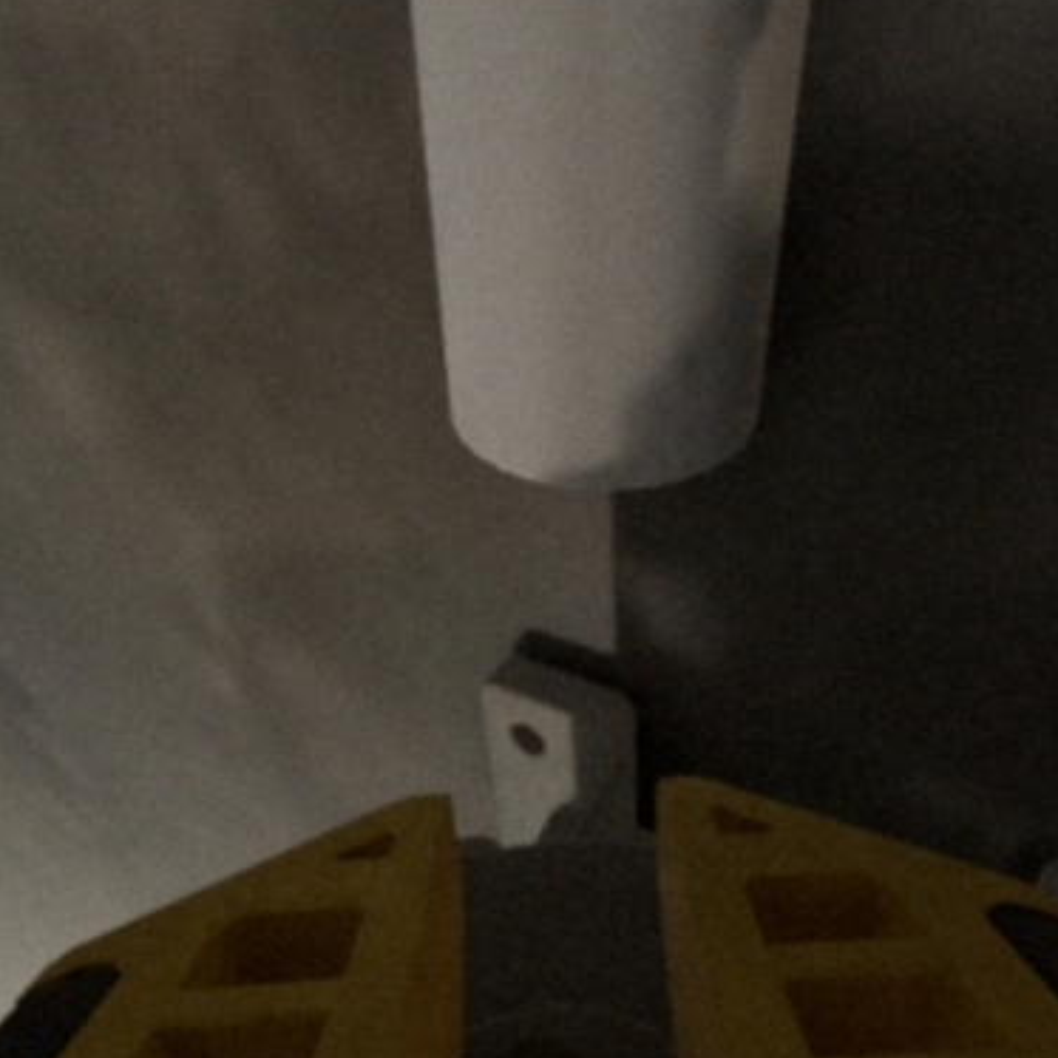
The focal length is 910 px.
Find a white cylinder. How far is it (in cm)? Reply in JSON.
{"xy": [557, 4], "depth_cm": 8.2}
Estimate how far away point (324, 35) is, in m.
0.147
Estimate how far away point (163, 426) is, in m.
0.232
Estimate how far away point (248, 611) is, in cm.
26.1
